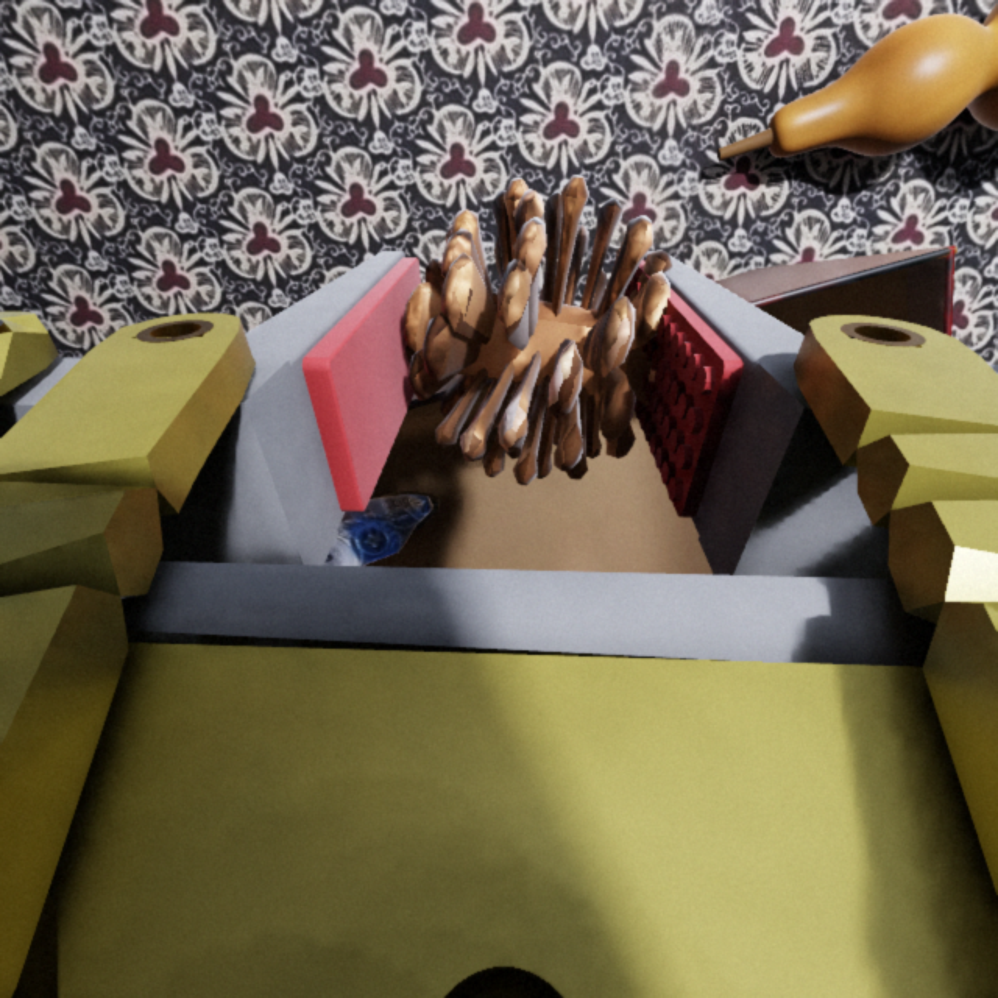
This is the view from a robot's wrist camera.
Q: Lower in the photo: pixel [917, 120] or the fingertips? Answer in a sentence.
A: The fingertips are lower in the photo.
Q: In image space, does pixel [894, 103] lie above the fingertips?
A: Yes.
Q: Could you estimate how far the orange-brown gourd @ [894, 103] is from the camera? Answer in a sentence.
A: The camera sees the orange-brown gourd @ [894, 103] at a depth of 178 mm.
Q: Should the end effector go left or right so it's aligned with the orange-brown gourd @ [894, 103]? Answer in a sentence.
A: Measured against the claw, the orange-brown gourd @ [894, 103] lies right.
